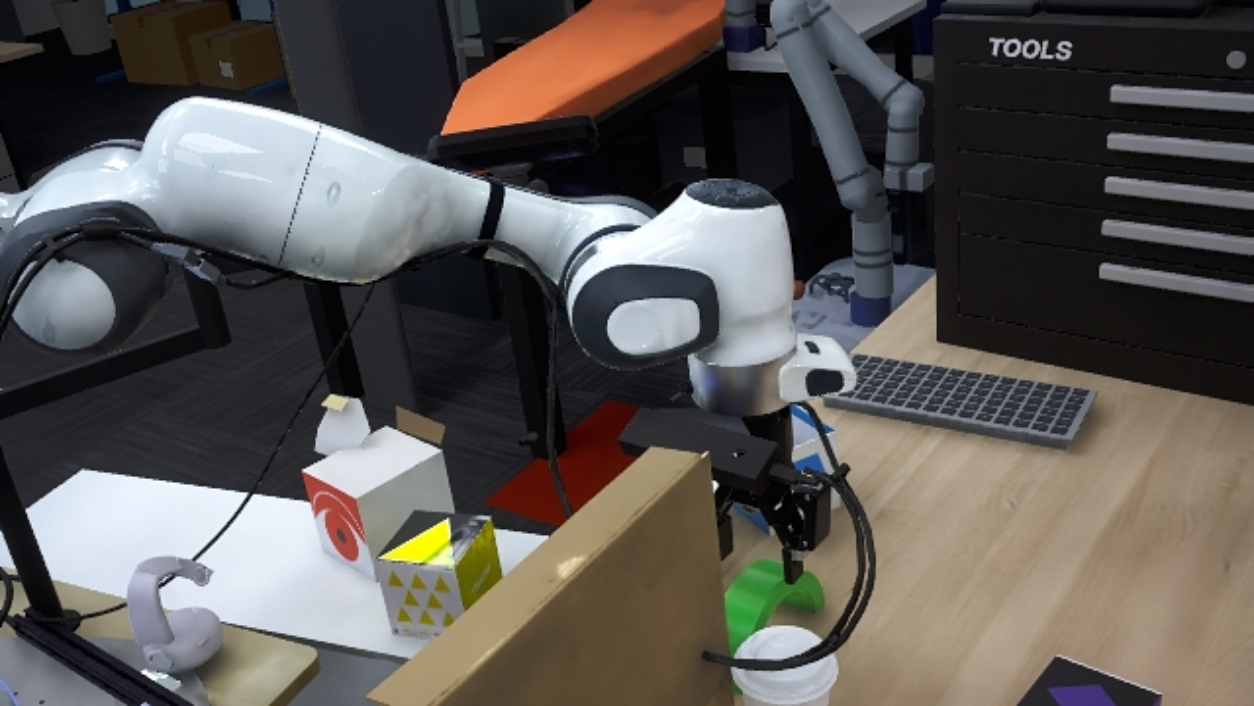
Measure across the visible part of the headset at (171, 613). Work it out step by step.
True size ≈ 8.4 cm
Endpoints: (129, 621), (205, 607)
Size in the image = sqrt((205 - 129)^2 + (621 - 607)^2) = 77 px
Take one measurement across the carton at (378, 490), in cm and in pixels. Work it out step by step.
True size ≈ 25.9 cm
Endpoints: (355, 570), (402, 408)
Size in the image = sqrt((402 - 355)^2 + (570 - 408)^2) = 169 px
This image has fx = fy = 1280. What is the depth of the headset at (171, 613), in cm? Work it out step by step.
Depth = focal length * true size / size in the image = 1280 * 8.4 / 77 = 139.6 cm
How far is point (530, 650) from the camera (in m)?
0.769
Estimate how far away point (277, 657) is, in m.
1.385
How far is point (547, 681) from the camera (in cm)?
79.1
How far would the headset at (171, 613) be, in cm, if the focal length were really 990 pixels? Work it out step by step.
Depth = focal length * true size / size in the image = 990 * 8.4 / 77 = 108.0 cm
